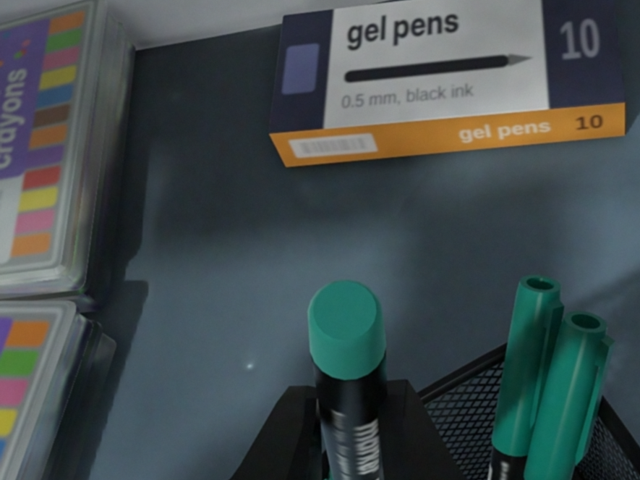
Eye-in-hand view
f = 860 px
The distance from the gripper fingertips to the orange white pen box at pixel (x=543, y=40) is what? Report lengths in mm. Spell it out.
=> two hundred ninety-six millimetres
